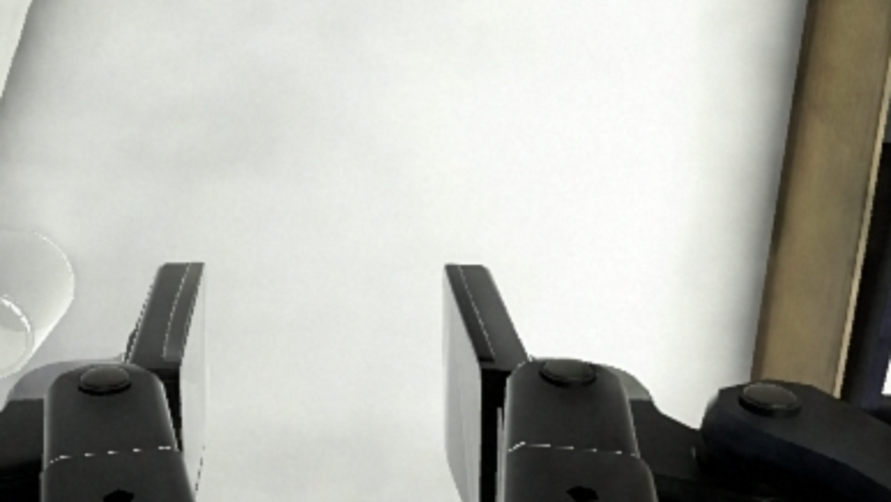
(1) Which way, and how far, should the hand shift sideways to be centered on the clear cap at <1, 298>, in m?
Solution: 0.067 left
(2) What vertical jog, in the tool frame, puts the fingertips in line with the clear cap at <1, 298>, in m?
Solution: 0.032 down
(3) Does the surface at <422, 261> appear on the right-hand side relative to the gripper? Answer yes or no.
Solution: yes
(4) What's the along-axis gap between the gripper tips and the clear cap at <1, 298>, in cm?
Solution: 9.7
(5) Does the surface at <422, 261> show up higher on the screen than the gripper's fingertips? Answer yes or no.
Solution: yes
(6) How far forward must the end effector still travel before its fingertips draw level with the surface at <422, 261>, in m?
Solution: 0.129
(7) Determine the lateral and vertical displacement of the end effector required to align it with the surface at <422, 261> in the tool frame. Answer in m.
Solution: 0.028 right, then 0.035 down
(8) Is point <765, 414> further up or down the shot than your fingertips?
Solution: down
